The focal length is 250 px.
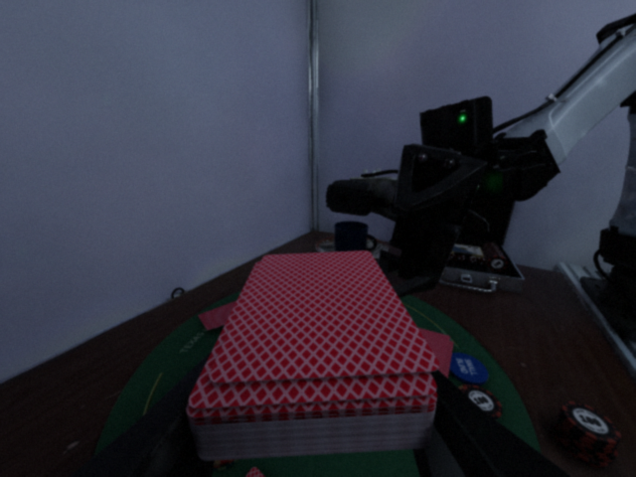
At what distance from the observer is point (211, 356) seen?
76mm

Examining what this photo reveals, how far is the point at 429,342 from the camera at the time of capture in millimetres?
371

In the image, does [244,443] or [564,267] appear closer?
[244,443]

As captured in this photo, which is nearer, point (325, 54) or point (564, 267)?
point (564, 267)

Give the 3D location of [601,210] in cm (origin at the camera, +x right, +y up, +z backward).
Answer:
(65.7, 6.6, -57.7)

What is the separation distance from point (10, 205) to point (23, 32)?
0.727ft

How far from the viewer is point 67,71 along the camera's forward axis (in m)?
0.356

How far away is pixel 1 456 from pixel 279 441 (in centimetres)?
38.5

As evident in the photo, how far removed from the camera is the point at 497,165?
28.9 cm

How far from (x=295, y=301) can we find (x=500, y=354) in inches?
15.83

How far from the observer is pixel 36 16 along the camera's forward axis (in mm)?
324

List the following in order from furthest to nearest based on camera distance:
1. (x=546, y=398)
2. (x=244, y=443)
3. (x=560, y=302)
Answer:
1. (x=560, y=302)
2. (x=546, y=398)
3. (x=244, y=443)

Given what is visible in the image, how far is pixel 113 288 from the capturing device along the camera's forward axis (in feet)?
1.478

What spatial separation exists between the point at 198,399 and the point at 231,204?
2.052 ft

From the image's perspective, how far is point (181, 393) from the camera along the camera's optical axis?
69 mm

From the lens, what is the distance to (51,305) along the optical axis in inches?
15.08

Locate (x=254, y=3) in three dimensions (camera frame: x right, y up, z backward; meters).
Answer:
(-0.153, 0.569, -0.603)
